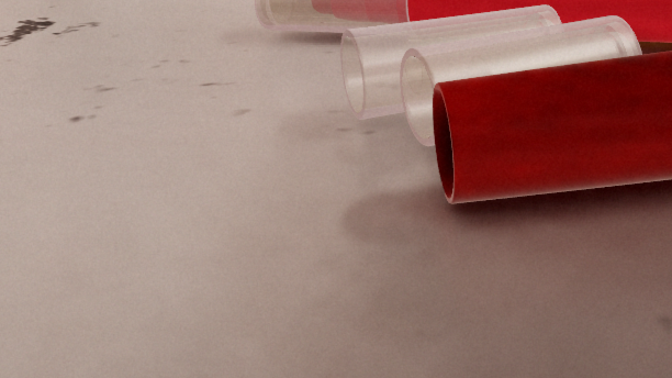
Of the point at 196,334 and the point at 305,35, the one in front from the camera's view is the point at 196,334.
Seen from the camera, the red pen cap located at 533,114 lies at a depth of 11.5 centimeters.
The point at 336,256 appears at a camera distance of 11.5 centimeters.
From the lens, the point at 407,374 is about 9.1 centimeters away.
